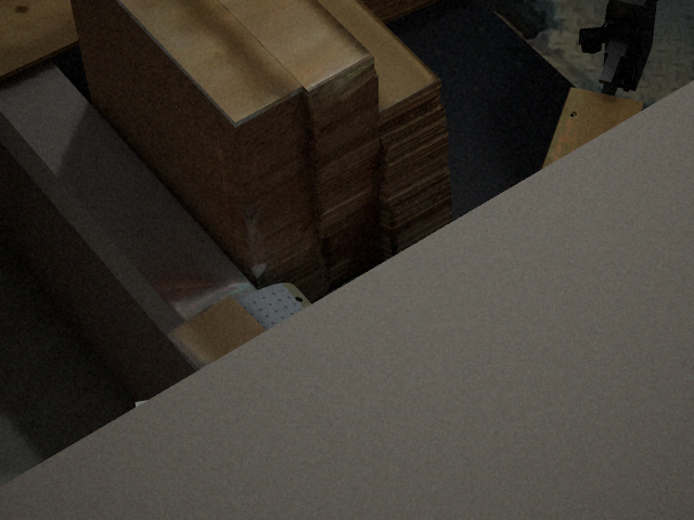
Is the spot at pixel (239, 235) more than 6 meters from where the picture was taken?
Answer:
no
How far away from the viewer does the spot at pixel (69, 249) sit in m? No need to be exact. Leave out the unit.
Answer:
3.0
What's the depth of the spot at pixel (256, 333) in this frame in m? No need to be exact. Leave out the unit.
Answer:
2.7
